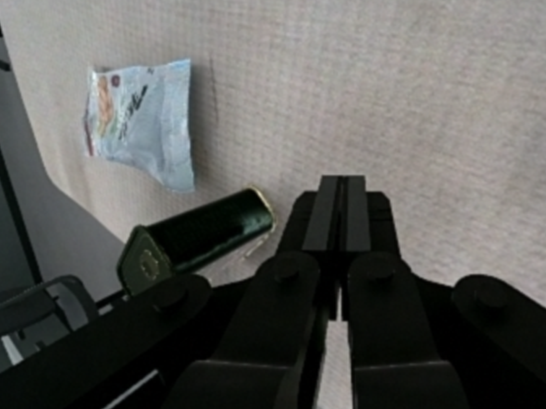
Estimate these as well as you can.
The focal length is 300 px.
pixel <249, 190> distance from viewpoint	276 millimetres
the white snack bag near <137, 133> depth	300 millimetres
the white snack bag near <137, 133> distance from pixel <249, 190>	108 millimetres
nearest pick (pixel <332, 304>, pixel <96, 117>)	Pixel <332, 304>
depth at pixel <171, 348>	55 millimetres
